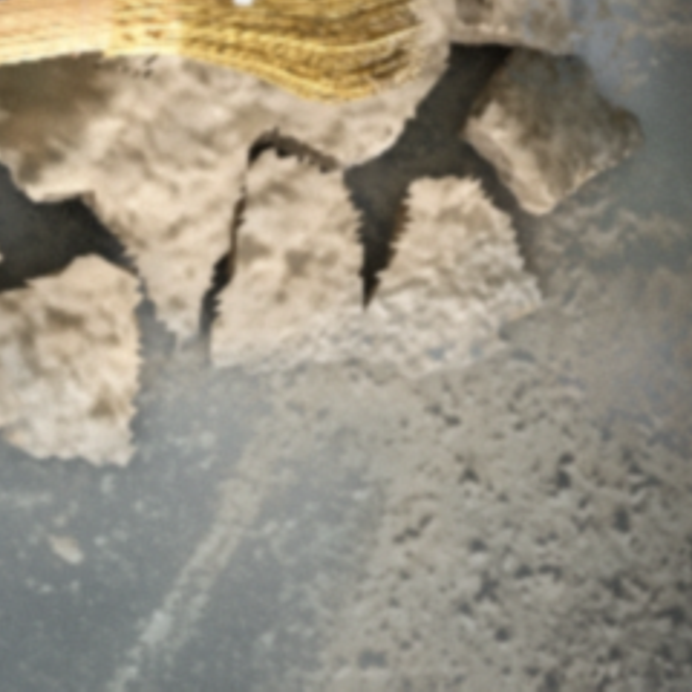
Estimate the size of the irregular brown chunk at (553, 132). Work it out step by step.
Physical size: about 5.1 cm
Edges: (497, 69), (590, 175)
Apparent size = sqrt((590 - 497)^2 + (175 - 69)^2) = 141 px
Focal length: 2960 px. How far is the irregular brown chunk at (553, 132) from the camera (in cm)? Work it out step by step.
Depth = focal length * physical size / apparent size = 2960 * 5.1 / 141 = 107.1 cm
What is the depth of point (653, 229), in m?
1.089
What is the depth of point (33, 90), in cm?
104.7
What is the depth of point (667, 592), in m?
1.068
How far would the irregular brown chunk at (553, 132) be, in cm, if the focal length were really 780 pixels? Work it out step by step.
Depth = focal length * physical size / apparent size = 780 * 5.1 / 141 = 28.2 cm
